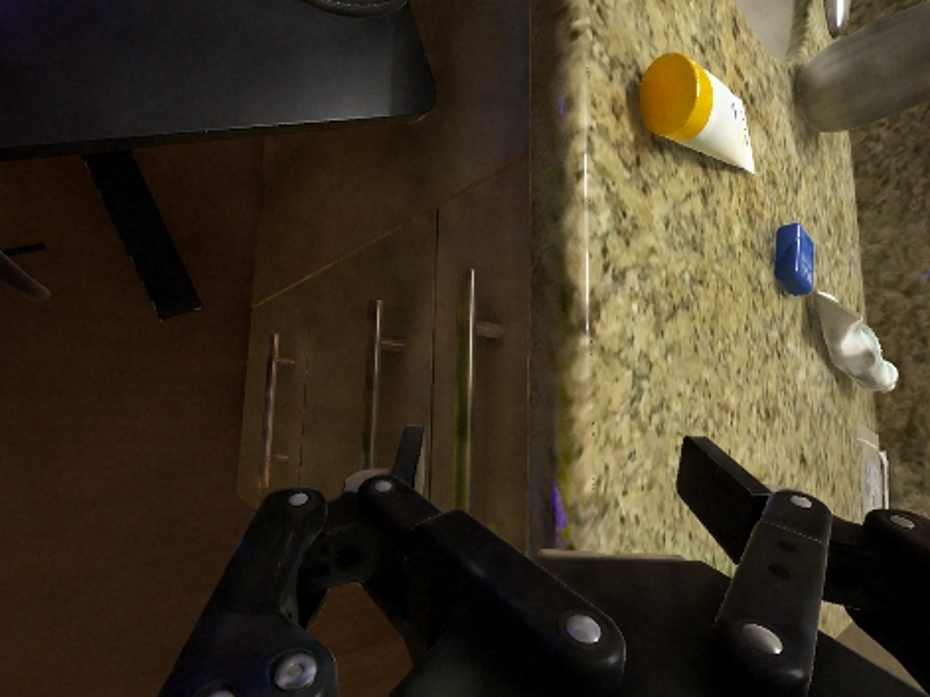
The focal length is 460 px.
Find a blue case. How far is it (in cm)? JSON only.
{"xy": [792, 251], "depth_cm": 37.5}
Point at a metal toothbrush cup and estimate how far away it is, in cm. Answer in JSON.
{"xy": [929, 64], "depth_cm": 39.2}
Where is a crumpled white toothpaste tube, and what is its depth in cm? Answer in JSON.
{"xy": [855, 346], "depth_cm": 42.7}
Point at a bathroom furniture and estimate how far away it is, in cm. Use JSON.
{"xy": [285, 407], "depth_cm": 63.3}
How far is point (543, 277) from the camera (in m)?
0.238
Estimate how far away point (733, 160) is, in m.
0.326
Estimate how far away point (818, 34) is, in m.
0.537
